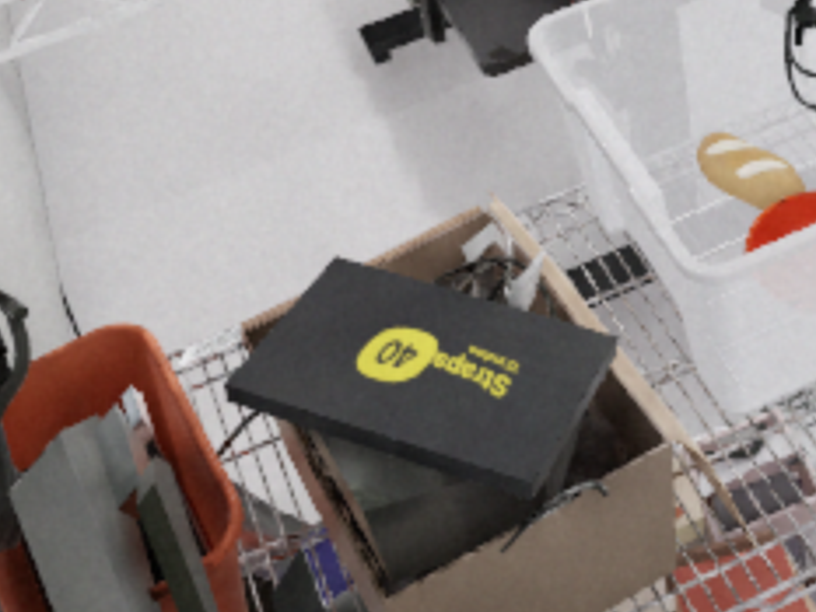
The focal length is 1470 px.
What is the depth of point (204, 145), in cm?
285.5
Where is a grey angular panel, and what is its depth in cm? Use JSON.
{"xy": [82, 501], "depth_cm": 101.9}
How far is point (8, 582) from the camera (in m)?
1.24
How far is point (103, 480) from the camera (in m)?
1.12
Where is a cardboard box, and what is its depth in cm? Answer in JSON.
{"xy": [436, 564], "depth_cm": 115.0}
